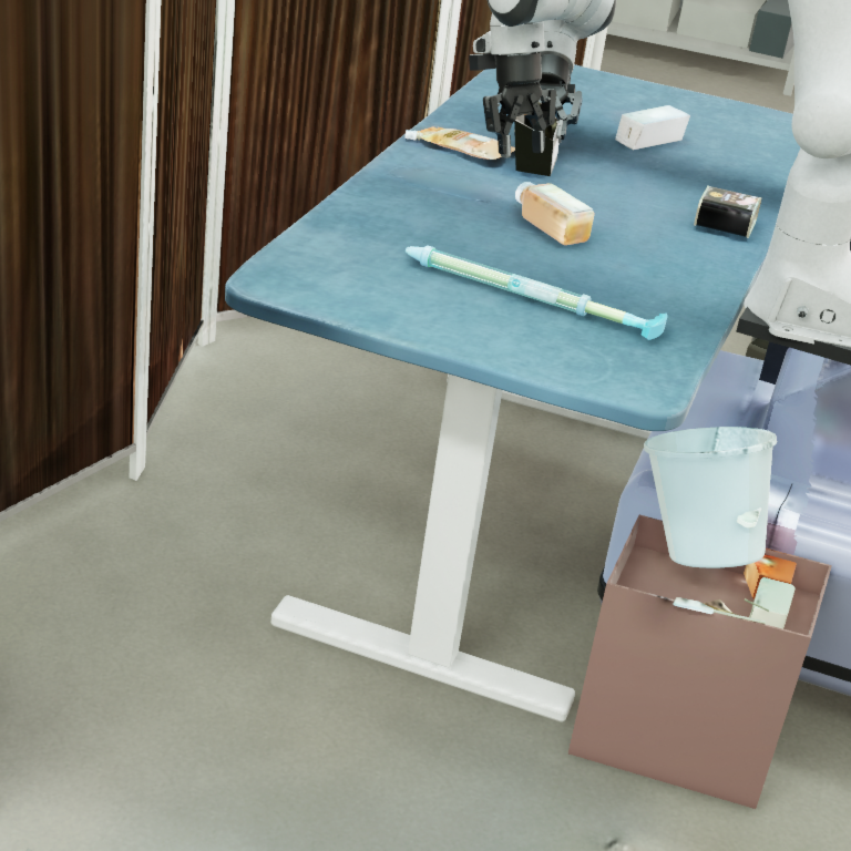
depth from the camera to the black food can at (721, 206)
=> 263 cm
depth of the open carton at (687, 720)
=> 246 cm
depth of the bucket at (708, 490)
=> 236 cm
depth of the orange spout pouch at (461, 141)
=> 286 cm
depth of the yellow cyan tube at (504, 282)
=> 237 cm
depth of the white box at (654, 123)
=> 295 cm
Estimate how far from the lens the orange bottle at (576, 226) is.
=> 254 cm
